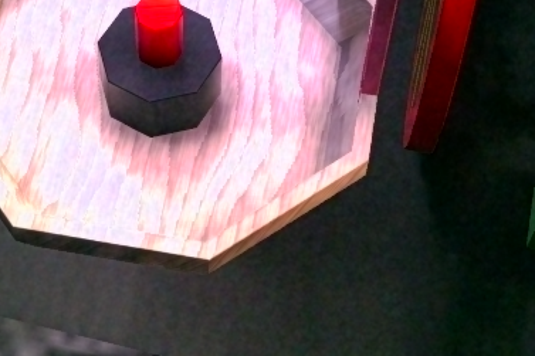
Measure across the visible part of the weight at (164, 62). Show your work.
Physical size ~ 2.5 cm
Endpoints: (101, 76), (219, 50)
Apparent size = sqrt((219 - 101)**2 + (76 - 50)**2) = 121 px
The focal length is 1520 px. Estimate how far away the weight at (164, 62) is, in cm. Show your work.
Depth = focal length * physical size / apparent size = 1520 * 2.5 / 121 = 31.4 cm
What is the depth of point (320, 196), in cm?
29.7
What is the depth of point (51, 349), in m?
0.382
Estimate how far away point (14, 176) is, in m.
0.312
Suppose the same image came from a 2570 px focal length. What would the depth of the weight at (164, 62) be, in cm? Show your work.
Depth = focal length * physical size / apparent size = 2570 * 2.5 / 121 = 53.1 cm
